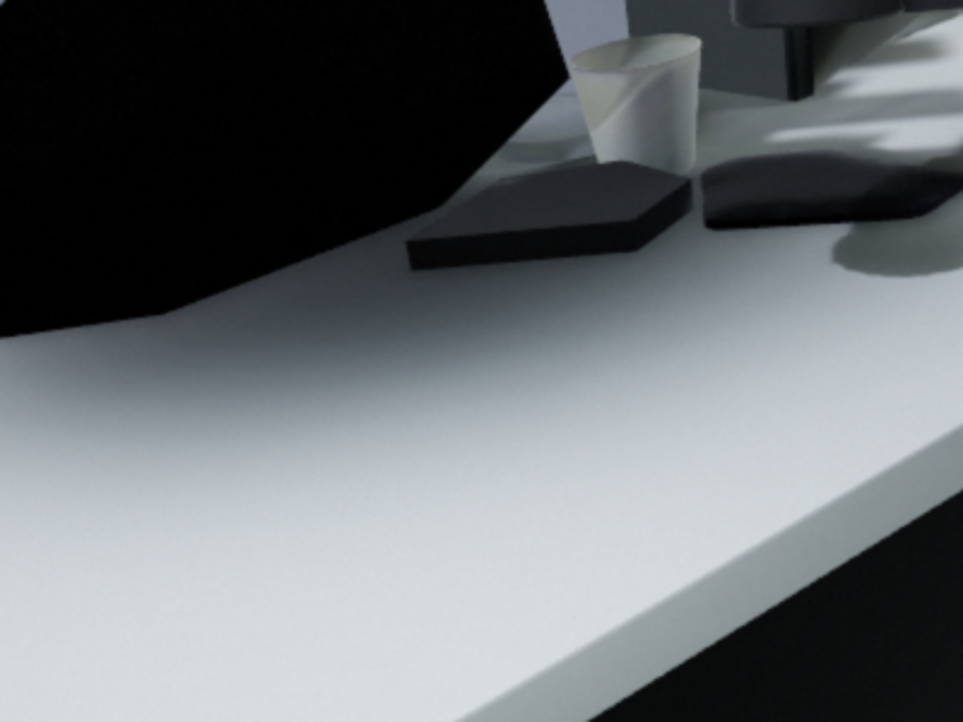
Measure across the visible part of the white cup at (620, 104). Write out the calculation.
Real size ≈ 7.7 cm
Edges: (580, 104), (697, 104)
Apparent size = 697 - 580 = 117 px
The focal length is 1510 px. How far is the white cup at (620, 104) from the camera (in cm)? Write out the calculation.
Distance = focal length · real size / apparent size = 1510 · 7.7 / 117 = 99.4 cm
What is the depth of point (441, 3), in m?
1.00
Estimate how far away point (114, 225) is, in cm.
92.9
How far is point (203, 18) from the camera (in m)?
0.90
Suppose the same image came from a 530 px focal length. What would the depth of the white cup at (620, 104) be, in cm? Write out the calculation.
Distance = focal length · real size / apparent size = 530 · 7.7 / 117 = 34.9 cm
